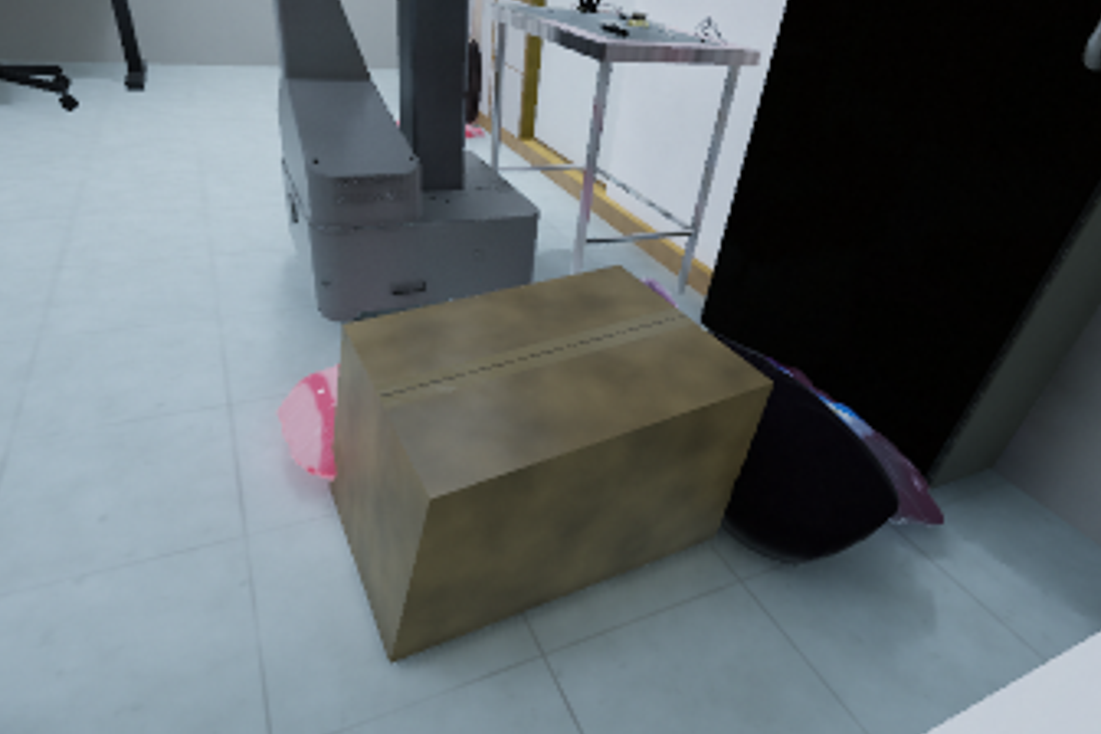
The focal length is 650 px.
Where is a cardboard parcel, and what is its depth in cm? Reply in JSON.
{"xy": [496, 512], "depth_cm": 72.6}
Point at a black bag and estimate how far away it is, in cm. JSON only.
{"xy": [794, 512], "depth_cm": 88.9}
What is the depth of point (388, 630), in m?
0.79
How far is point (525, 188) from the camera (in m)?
2.29
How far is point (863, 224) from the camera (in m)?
1.12
